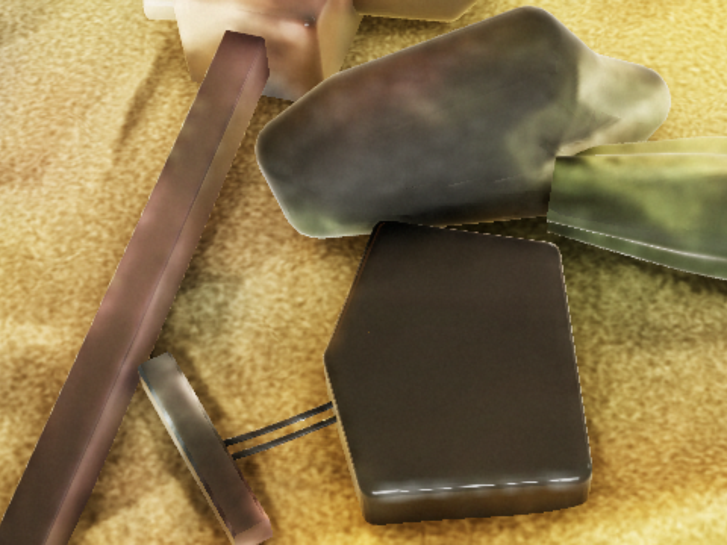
In camera coordinates, point (173, 117) has a depth of 55.2 cm.
In this image, the depth of point (326, 194) is roughly 47.3 cm.
Point (146, 173) has a depth from the camera of 53.6 cm.
From where the picture was taken, point (256, 12) is about 52.3 cm away.
